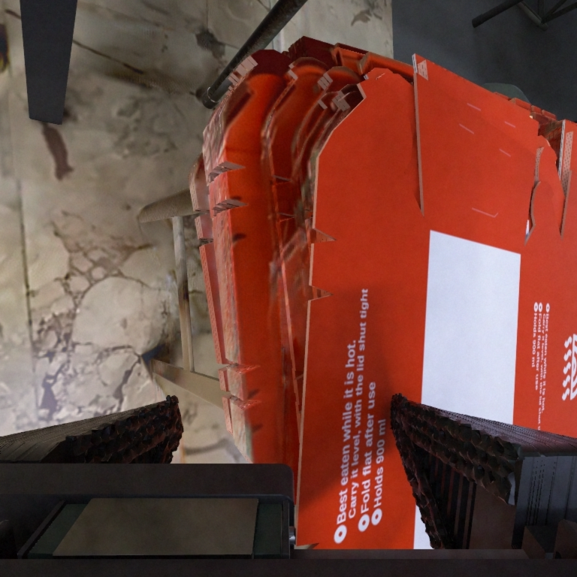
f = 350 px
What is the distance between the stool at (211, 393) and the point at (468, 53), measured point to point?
Approximately 145.3 centimeters

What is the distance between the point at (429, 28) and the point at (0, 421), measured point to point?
Approximately 147.1 centimeters

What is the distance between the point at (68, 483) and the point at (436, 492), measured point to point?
Approximately 10.8 centimeters

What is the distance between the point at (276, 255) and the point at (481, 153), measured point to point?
Approximately 13.0 centimeters

